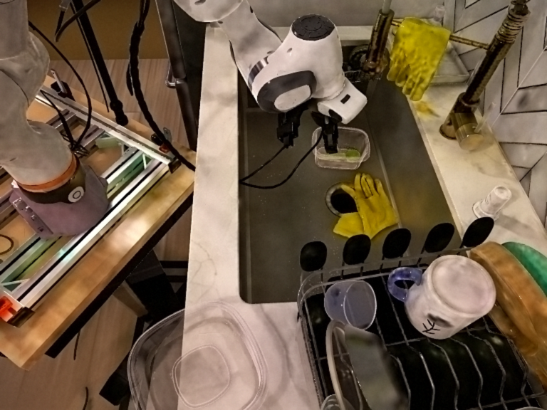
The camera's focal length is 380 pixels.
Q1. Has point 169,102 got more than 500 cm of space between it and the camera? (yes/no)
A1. No.

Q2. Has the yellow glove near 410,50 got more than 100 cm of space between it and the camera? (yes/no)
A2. No.

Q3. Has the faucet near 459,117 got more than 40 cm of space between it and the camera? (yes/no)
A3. Yes.

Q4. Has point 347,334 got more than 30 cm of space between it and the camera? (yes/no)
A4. Yes.

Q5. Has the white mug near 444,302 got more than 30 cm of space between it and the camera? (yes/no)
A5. Yes.

